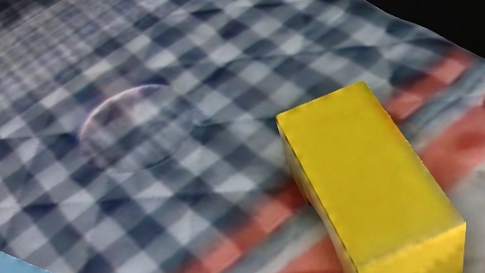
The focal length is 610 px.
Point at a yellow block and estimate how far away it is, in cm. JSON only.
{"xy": [391, 238], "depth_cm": 14.8}
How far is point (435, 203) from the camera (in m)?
0.151
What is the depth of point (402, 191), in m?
0.155
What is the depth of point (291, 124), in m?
0.176
